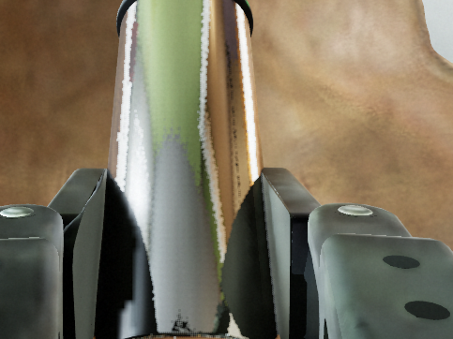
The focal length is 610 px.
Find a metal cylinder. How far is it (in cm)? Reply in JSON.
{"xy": [158, 186], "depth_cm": 10.4}
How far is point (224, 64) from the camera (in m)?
0.125
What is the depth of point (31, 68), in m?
0.230
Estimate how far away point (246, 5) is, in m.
0.144
